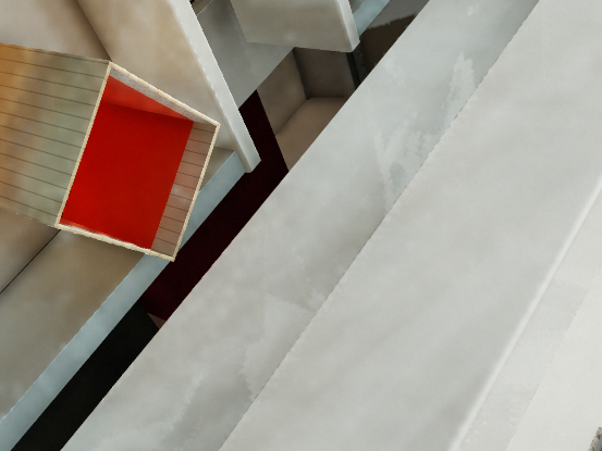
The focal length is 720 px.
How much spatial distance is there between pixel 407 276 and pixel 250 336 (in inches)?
2.93

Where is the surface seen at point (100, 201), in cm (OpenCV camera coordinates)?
(-10.4, -1.2, 37.4)

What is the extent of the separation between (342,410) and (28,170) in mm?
165

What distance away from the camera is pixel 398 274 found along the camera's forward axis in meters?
0.261

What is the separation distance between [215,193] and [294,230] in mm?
73

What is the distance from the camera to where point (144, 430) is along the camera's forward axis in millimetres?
277

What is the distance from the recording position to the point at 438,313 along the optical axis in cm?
24.4

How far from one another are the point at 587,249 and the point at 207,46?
0.648 ft

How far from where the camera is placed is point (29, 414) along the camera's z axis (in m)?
0.320

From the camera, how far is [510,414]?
246 mm

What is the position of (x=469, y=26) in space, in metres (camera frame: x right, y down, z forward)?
(0.091, -0.107, 0.402)

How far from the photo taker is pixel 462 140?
30.0cm

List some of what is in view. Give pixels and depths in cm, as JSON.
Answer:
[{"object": "wooden box", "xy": [57, 161], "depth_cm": 29.0}]

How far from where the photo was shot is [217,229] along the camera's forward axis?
71.7 cm

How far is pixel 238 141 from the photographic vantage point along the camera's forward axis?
38.8 cm

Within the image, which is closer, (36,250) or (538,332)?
(538,332)

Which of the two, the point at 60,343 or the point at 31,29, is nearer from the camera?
the point at 60,343

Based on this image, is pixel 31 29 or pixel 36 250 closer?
pixel 31 29
